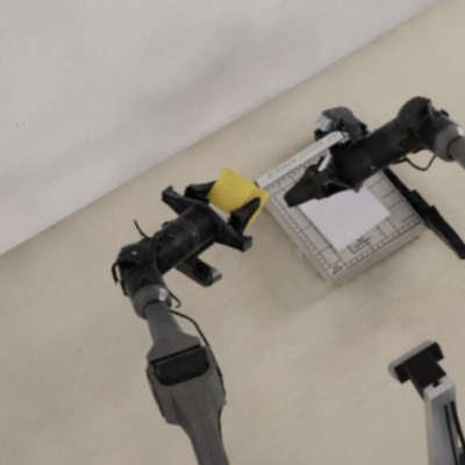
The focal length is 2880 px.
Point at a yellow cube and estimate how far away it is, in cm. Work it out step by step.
Pixel: (231, 190)
Endpoints: (226, 213), (247, 180)
Apparent size = √((247 − 226)² + (213 − 180)²) = 39 px
True size ≈ 6.0 cm
Depth = focal length × true size ÷ apparent size = 2880 × 6.0 ÷ 39 = 443.1 cm
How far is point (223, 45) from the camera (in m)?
4.46
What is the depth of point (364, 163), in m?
4.33
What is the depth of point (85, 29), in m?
4.22
